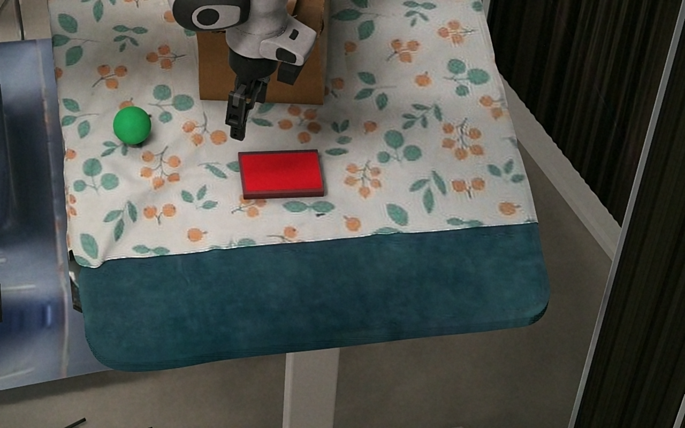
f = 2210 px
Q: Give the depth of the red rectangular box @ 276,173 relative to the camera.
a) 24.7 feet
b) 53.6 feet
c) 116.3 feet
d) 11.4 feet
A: d
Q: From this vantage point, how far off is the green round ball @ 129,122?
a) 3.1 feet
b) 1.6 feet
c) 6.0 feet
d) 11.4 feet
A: d
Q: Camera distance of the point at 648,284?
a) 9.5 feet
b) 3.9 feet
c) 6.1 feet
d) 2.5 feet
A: a
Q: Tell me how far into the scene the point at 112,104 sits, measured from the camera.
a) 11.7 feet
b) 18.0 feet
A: a
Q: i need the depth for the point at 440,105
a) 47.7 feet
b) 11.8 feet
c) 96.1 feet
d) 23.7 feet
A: b
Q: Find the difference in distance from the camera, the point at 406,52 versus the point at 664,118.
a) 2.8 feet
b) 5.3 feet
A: a
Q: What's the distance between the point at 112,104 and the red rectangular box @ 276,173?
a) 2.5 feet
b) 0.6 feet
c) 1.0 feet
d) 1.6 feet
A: c
